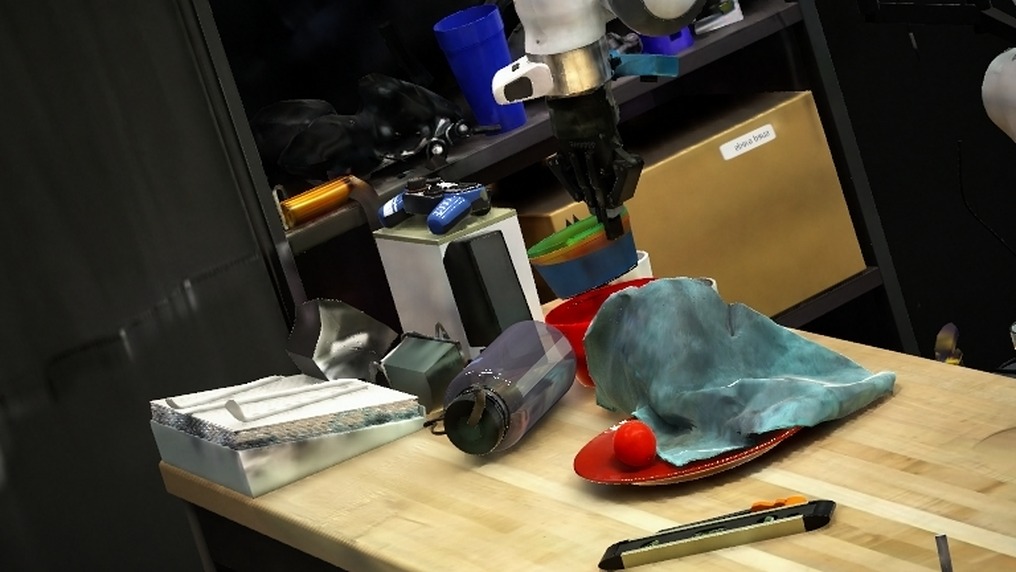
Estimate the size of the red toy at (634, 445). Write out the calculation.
Real size ≈ 4.5 cm
Endpoints: (634, 421), (634, 465)
Size in the image = 465 - 421 = 44 px
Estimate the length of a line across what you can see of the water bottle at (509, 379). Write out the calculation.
Real size ≈ 9.5 cm
Endpoints: (482, 352), (545, 415)
Size in the image = sqrt((545 - 482)^2 + (415 - 352)^2) = 89 px
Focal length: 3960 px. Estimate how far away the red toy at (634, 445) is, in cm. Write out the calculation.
Distance = focal length * real size / size in the image = 3960 * 4.5 / 44 = 405.0 cm
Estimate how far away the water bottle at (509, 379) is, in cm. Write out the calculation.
Distance = focal length * real size / size in the image = 3960 * 9.5 / 89 = 422.7 cm
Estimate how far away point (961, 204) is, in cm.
544.3
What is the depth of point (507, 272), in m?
4.446
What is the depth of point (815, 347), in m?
4.079
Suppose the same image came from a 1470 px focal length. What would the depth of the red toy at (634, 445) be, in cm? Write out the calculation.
Distance = focal length * real size / size in the image = 1470 * 4.5 / 44 = 150.3 cm
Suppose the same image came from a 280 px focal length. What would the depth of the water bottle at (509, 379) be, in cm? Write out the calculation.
Distance = focal length * real size / size in the image = 280 * 9.5 / 89 = 29.9 cm
